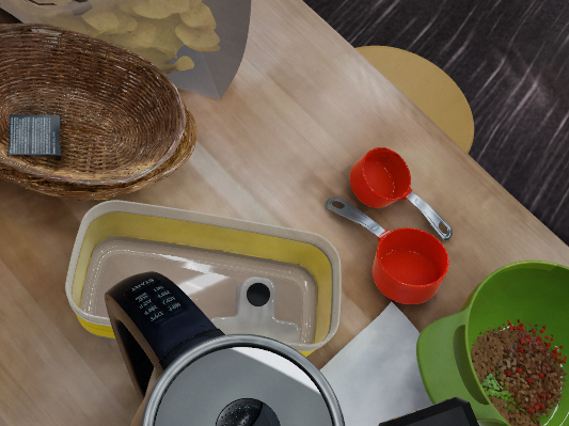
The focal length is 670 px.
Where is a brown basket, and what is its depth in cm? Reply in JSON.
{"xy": [159, 136], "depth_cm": 67.0}
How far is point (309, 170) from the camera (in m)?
0.748
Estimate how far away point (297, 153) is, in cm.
75.6
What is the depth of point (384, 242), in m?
0.693
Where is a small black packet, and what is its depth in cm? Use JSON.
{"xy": [33, 132], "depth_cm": 64.2}
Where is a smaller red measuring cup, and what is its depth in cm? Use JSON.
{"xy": [379, 187], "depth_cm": 74.7}
